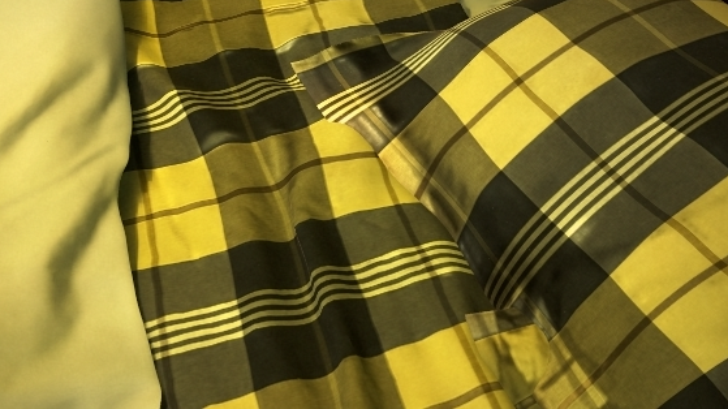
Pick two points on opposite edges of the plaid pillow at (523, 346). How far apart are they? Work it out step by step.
True span ≈ 6.0 cm
Edges: (491, 369), (543, 333)
Span in the image = sqrt((543 - 491)^2 + (369 - 333)^2) = 63 px
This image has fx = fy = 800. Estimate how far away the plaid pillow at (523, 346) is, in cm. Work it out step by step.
Distance from the camera = focal length * true span / span in the image = 800 * 6.0 / 63 = 76.2 cm
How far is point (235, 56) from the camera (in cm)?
106.9
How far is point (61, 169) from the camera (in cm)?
85.3
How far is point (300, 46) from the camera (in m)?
1.086
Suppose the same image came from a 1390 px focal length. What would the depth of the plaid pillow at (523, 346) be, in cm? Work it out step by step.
Distance from the camera = focal length * true span / span in the image = 1390 * 6.0 / 63 = 132.4 cm
